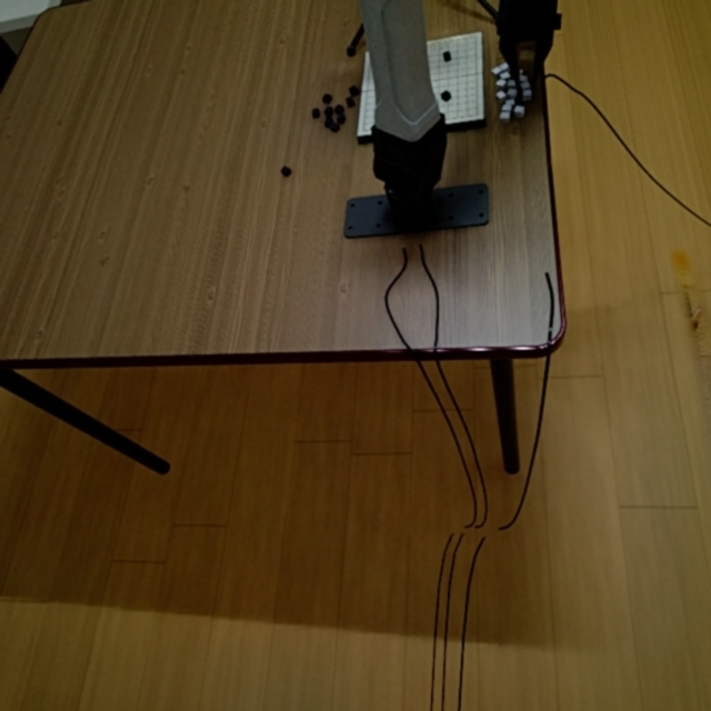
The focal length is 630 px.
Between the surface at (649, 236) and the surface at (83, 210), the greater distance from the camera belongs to the surface at (649, 236).
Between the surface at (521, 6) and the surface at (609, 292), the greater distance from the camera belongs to the surface at (609, 292).
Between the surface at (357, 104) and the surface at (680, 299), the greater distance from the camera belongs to the surface at (680, 299).
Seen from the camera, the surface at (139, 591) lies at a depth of 1.51 m.
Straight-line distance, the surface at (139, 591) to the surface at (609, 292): 1.37 m.
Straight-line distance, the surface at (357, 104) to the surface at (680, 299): 0.97 m.
